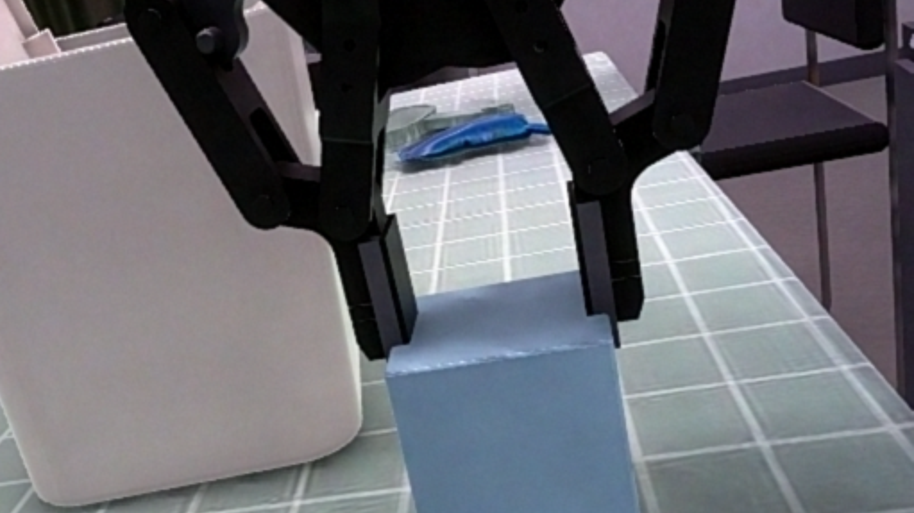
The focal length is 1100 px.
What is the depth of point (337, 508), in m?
0.375
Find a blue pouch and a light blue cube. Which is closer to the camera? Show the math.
Blue pouch: pixel (444, 143), depth ≈ 82.9 cm
Light blue cube: pixel (499, 433), depth ≈ 25.0 cm
Depths: 25.0 < 82.9
Closer: light blue cube
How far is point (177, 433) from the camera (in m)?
0.403
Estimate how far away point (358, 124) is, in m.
0.238
